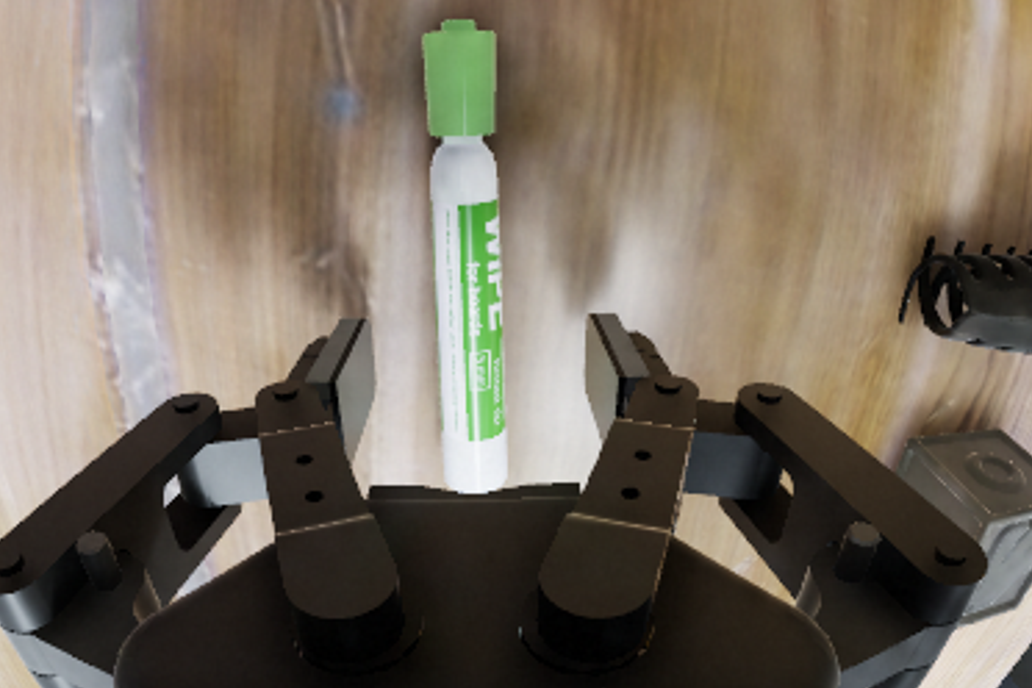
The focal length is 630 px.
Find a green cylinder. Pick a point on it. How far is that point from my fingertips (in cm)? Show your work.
Where the fingertips would meet: pixel (478, 357), depth ≈ 15.4 cm
Green cylinder: pixel (456, 92), depth ≈ 13.8 cm
Ahead = object depth − fingertip depth = 13.8 − 15.4 = -1.6 cm
Right of the fingertips ≈ -0.5 cm
Down from the fingertips ≈ -6.1 cm
Distance = √(ahead² + right² + down²) = √((-1.6)² + (-0.5)² + (-6.1)²) = 6.3 cm
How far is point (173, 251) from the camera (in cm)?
16.7
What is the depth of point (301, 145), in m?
0.158
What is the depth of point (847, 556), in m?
0.068
